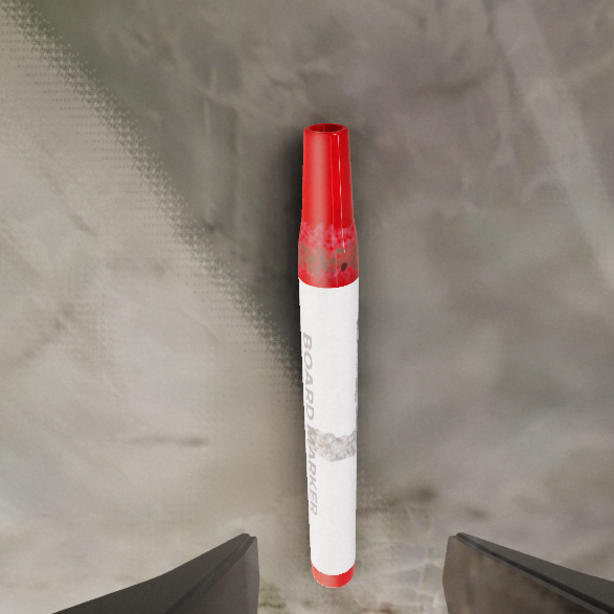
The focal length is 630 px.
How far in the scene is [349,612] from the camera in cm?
21.7

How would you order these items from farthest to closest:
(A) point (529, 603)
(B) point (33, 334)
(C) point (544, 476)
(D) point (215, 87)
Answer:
(C) point (544, 476), (B) point (33, 334), (D) point (215, 87), (A) point (529, 603)

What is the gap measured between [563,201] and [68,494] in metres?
0.16

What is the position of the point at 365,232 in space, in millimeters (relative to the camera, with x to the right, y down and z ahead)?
(14, -18, 149)

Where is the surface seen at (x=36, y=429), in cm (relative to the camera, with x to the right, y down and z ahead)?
(-7.6, 3.4, 17.8)

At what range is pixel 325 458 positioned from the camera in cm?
16.4

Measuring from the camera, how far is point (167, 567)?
0.674ft

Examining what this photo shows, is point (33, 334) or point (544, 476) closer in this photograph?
point (33, 334)

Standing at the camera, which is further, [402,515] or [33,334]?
[402,515]

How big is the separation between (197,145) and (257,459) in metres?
0.09

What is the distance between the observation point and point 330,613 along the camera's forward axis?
21.7cm

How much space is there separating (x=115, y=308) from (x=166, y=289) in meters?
0.01

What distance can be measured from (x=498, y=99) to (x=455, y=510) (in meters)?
0.12

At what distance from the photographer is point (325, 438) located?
16.1 centimetres

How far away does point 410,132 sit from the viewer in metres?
0.14

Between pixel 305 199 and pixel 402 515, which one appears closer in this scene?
pixel 305 199

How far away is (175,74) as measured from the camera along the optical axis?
0.13 meters

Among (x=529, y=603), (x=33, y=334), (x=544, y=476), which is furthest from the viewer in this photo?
(x=544, y=476)

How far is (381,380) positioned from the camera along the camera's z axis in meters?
0.17

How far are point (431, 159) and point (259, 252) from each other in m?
0.04

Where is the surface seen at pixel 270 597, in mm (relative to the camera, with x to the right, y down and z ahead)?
(-12, 98, 213)

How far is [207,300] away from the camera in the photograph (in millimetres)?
158
